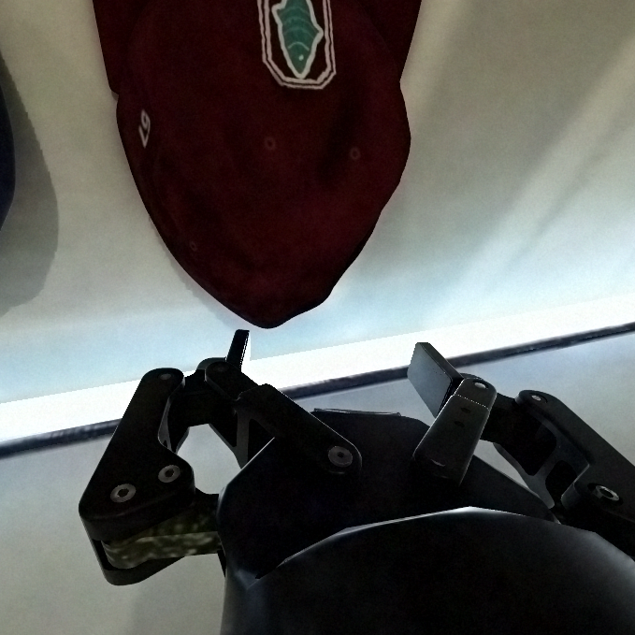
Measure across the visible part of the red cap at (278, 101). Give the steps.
True span: about 16.4 cm
Opposite edges: (117, 101), (404, 101)
Apparent span = 404 - 117 = 287 px
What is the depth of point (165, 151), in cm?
17.2
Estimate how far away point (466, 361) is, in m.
0.392
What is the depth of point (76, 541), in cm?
25.1
